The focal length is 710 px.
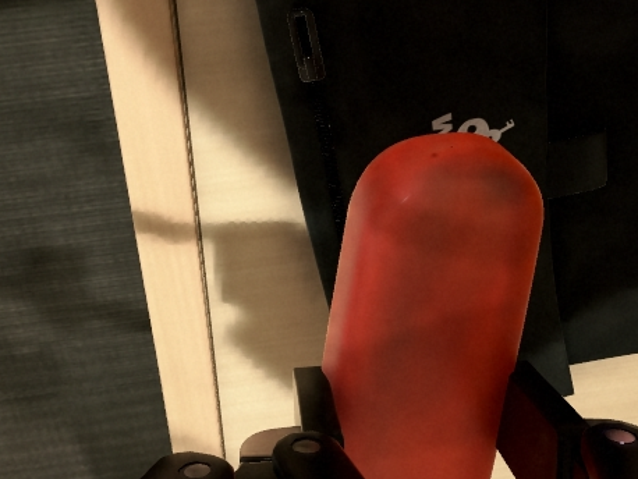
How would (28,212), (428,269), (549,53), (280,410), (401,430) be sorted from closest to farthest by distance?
(428,269)
(401,430)
(549,53)
(280,410)
(28,212)

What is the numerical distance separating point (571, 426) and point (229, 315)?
0.416ft

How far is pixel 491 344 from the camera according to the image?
0.490 ft

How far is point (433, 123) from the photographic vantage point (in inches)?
7.82

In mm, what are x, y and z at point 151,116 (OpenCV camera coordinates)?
(-46, -34, 193)

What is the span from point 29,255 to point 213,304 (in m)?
0.834

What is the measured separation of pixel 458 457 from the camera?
0.543 feet

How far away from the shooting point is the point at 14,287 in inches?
39.32

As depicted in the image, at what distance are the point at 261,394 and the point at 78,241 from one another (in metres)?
0.792

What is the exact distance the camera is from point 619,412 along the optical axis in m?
0.290

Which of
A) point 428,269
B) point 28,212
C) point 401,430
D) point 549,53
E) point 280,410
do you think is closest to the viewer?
point 428,269

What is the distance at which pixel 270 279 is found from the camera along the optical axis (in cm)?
22.9

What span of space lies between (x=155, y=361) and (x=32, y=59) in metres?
0.495

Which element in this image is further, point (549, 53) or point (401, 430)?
point (549, 53)

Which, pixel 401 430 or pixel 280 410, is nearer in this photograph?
pixel 401 430

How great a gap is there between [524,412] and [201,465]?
0.070 meters

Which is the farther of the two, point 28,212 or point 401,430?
point 28,212

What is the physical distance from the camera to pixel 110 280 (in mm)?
1019

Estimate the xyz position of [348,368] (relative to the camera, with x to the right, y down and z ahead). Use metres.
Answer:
(0.006, 0.026, 0.145)

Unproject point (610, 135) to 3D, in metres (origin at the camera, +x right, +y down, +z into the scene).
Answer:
(0.086, -0.031, 0.218)

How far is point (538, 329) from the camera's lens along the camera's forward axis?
242 millimetres

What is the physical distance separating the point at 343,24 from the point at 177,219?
0.252ft

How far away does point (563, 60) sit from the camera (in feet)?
0.664
